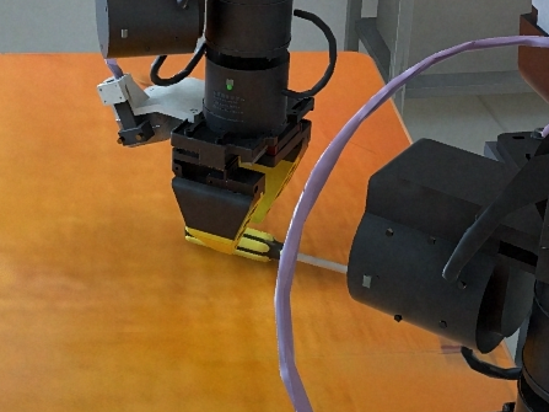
Q1. The point at (274, 267) and the point at (256, 64): distance? [m] Roughly is fine.
A1. 0.16

Q2. The point at (260, 122) and the point at (317, 140): distance? [m] Roughly is fine.
A2. 0.25

Q3. The point at (439, 44) and the point at (462, 87): distance? [m] Roughly is fine.
A3. 0.11

Q4. Guess how far the point at (439, 44) is from the lens. [m] Roughly is fine.
A4. 2.80

Q5. Between the point at (462, 87) and the point at (260, 122), what's closest to the camera?
A5. point at (260, 122)

